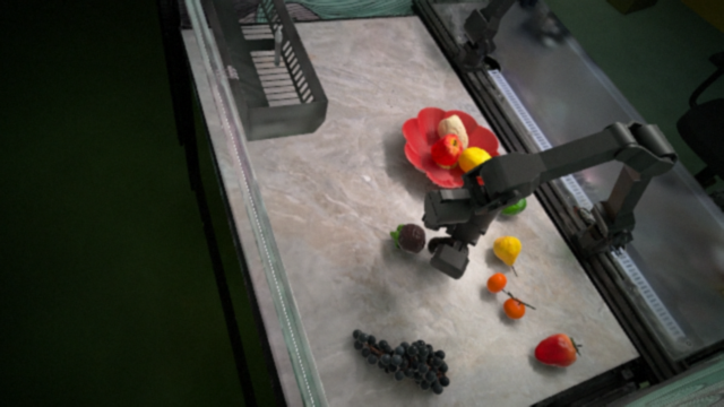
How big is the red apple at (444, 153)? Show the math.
Actual size ≈ 7.6 cm
Opposite edges: (435, 162), (459, 139)
Size in pixels = √((459 - 435)² + (162 - 139)²) = 33 px
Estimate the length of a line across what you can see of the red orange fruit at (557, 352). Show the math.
Actual size ≈ 6.2 cm
Opposite edges: (554, 366), (562, 333)
Size in pixels = √((562 - 554)² + (366 - 333)²) = 34 px
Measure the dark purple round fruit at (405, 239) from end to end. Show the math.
Actual size ≈ 6.4 cm
Opposite edges: (393, 239), (425, 239)
Size in pixels = 425 - 393 = 32 px
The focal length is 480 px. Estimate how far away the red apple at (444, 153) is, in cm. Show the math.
Depth = focal length × actual size / size in pixels = 480 × 7.6 / 33 = 110.5 cm
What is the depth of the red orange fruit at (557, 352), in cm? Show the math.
Depth = focal length × actual size / size in pixels = 480 × 6.2 / 34 = 87.5 cm
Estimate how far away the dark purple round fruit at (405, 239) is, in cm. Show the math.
Depth = focal length × actual size / size in pixels = 480 × 6.4 / 32 = 96.0 cm
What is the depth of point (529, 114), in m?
1.323
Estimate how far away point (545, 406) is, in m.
0.921
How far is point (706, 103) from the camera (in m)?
2.060
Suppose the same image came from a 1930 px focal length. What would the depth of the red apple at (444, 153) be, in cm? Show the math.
Depth = focal length × actual size / size in pixels = 1930 × 7.6 / 33 = 444.5 cm
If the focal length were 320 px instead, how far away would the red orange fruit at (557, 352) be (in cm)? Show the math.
Depth = focal length × actual size / size in pixels = 320 × 6.2 / 34 = 58.4 cm
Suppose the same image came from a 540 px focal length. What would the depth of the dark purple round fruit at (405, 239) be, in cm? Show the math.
Depth = focal length × actual size / size in pixels = 540 × 6.4 / 32 = 108.0 cm
